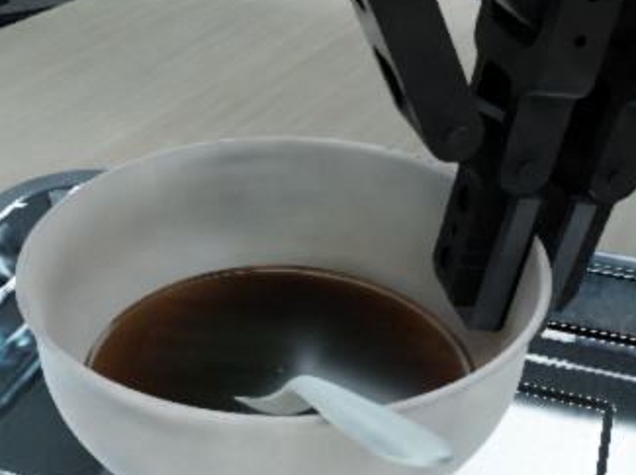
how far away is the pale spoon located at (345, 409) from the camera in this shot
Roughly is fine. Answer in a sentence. The pale spoon located at (345, 409) lies at roughly 0.16 m from the camera.
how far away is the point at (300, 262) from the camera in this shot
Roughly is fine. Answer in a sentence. The point at (300, 262) lies at roughly 0.28 m from the camera.
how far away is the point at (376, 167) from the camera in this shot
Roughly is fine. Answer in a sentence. The point at (376, 167) lies at roughly 0.27 m from the camera.
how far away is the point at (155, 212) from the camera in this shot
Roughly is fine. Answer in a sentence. The point at (155, 212) lies at roughly 0.27 m from the camera.
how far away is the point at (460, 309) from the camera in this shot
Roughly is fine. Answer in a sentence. The point at (460, 309) lies at roughly 0.24 m from the camera.
